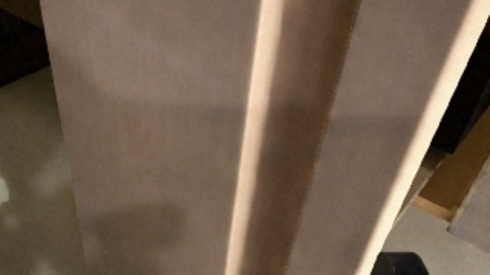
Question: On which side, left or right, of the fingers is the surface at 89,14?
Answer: left

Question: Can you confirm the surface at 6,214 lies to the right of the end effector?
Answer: no

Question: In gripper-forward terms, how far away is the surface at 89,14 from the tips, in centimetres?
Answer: 8.3 cm

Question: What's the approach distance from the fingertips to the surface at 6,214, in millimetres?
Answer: 281 mm

